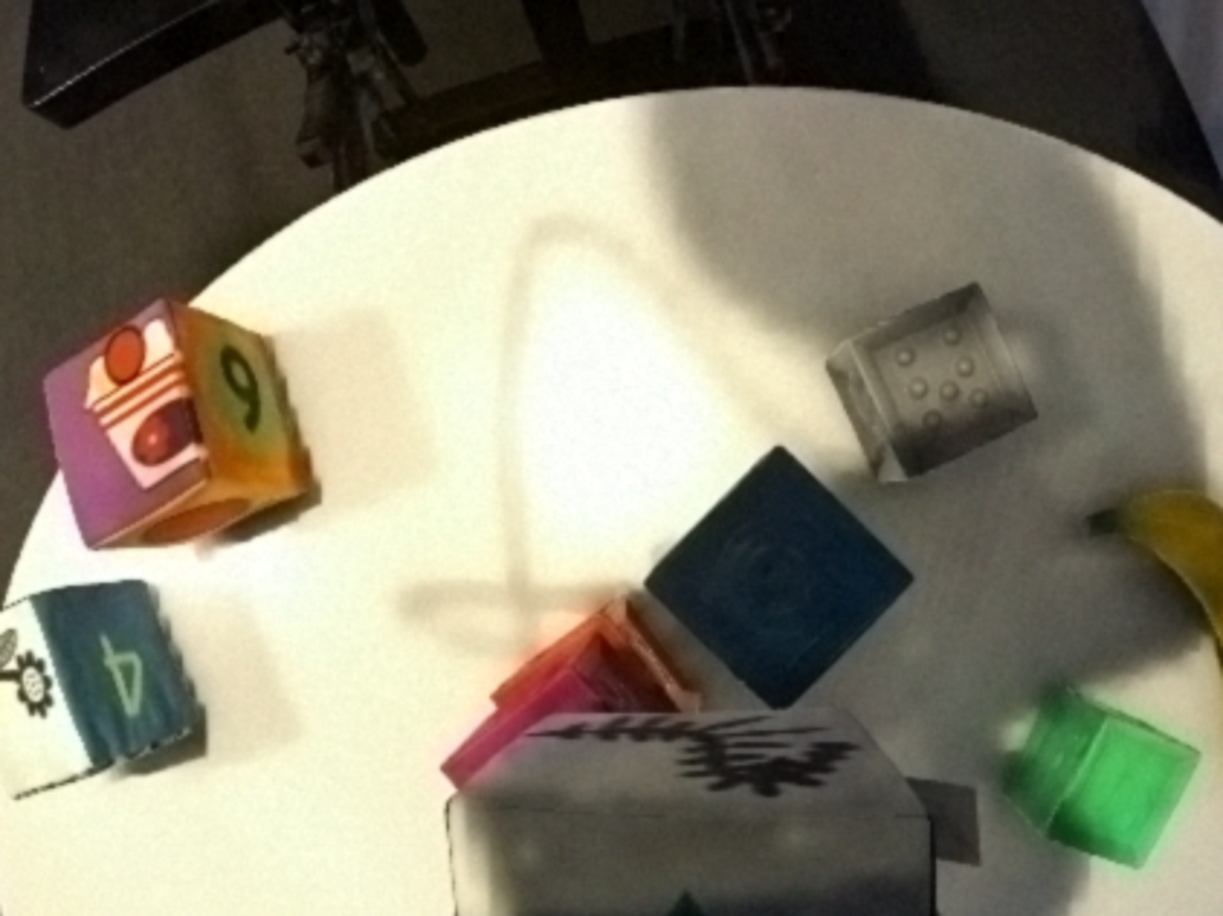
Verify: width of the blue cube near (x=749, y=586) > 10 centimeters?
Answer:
No.
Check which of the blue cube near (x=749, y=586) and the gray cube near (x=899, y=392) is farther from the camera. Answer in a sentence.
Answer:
It would be the gray cube.
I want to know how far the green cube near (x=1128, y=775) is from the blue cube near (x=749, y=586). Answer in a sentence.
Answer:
My estimate is 18.5 centimeters.
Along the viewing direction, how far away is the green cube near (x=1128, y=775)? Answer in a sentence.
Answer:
Its depth is about 26.5 centimeters.
